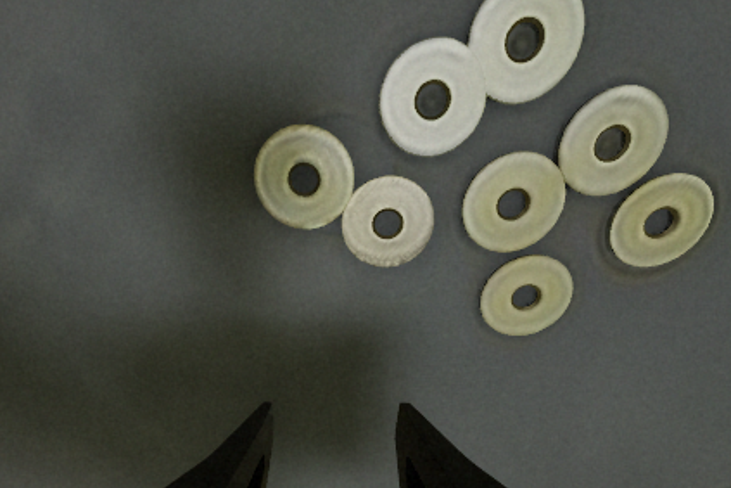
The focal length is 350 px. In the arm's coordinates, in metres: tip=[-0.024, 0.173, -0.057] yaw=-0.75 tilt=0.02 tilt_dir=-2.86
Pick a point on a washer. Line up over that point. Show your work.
Washer: at (356, 211)
Where the gripper would land: (336, 352)
Gap right in the picture ≈ 0.003 m
Gap up in the picture ≈ 0.058 m
Picture right, in the arm's axes = (cos(yaw), sin(yaw)) = (cos(-0.75), sin(-0.75)) = (0.732, -0.682)
Picture up, in the arm's axes = (-sin(yaw), cos(yaw)) = (0.682, 0.732)
Move = gap right × picture right + gap up × picture up = 0.003 × (0.732, -0.682) + 0.058 × (0.682, 0.732) = (0.042, 0.040) m
New position = tip + move = (-0.024, 0.173) + (0.042, 0.040) = (0.018, 0.213) m
Distance to move = √(0.042² + 0.040²) = 0.058 m
Lined up to begin with (within 0.02 m)? 0.058 ≥ 0.02, so no
